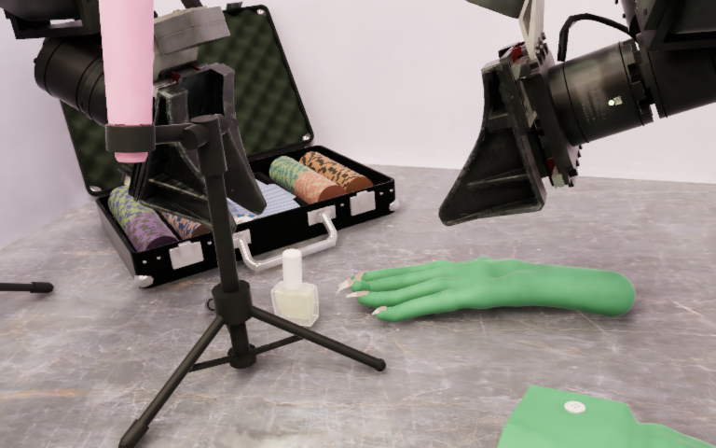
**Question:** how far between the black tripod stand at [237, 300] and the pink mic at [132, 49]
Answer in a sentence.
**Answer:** I get 18 centimeters.

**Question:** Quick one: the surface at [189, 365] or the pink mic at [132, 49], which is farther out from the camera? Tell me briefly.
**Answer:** Farther: the surface at [189, 365]

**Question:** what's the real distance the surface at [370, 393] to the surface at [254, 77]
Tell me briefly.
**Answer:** 56 centimeters or so.

